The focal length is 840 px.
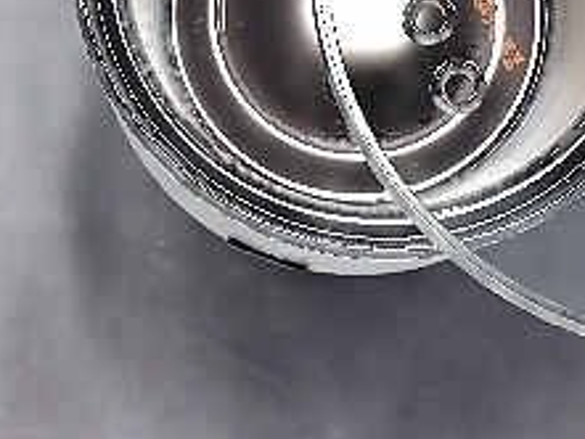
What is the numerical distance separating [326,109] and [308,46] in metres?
0.03

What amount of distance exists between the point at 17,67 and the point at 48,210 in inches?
3.06

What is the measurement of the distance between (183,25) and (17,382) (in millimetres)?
199

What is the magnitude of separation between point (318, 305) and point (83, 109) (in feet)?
0.53

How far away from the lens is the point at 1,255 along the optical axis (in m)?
0.43

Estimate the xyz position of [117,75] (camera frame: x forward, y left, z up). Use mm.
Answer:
(312, 66, 54)

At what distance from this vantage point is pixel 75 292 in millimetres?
432

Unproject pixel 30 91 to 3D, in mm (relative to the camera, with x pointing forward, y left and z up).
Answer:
(437, 138, 68)

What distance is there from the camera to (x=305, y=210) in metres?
0.31

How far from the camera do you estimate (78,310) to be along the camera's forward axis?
1.417ft

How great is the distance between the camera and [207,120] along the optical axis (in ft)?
1.29

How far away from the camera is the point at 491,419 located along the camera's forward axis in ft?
1.45

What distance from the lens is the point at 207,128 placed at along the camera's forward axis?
0.39 meters

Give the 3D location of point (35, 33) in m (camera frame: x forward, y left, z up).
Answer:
(0.439, 0.136, 0.099)

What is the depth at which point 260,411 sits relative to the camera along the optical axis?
0.43 meters

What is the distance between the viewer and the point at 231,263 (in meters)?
0.44
